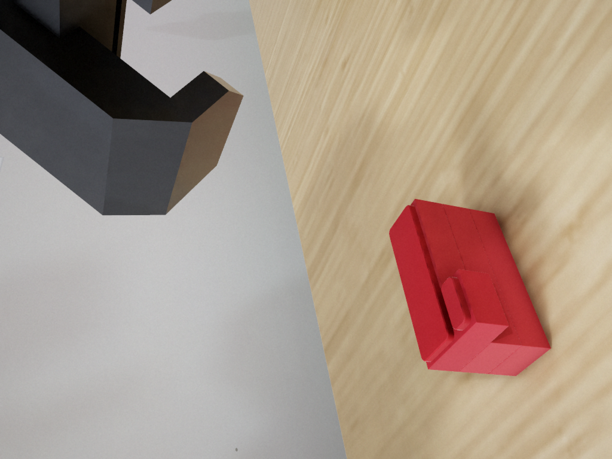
Pixel [19, 129] and pixel [532, 193]: how much farther off is the second one? Use a full sentence. -> In this image, pixel [532, 193] is behind pixel [19, 129] by roughly 2.2 in.
Please report the distance between the lens and pixel [118, 59]. Use a full sentence. -> From where the picture was taken, pixel [118, 59] is about 4.1 in away.
Who is nearer to the camera, pixel [54, 85] or pixel [539, 317]? Use a full sentence. -> Of pixel [54, 85] and pixel [539, 317], nearest the camera position is pixel [54, 85].
I'd like the distance from the camera to pixel [496, 52]. Use a full sentence. -> The distance from the camera to pixel [496, 52] is 7.9 in.
how far away is pixel [99, 101] from the camera in this shot
Use a full sentence. -> Measured from the camera, pixel [99, 101] is 3.9 in away.
